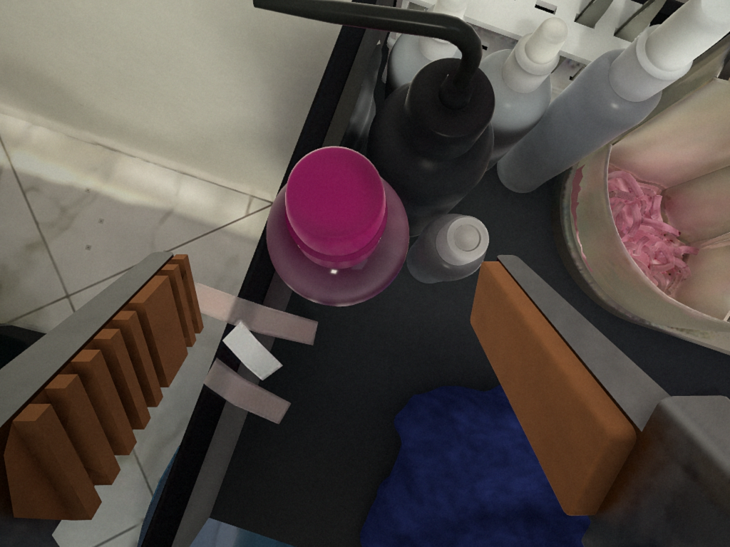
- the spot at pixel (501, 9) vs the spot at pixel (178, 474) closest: the spot at pixel (178, 474)
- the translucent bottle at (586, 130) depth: 17.2 cm
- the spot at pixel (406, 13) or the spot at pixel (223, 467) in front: the spot at pixel (406, 13)
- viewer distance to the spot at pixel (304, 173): 8.8 cm
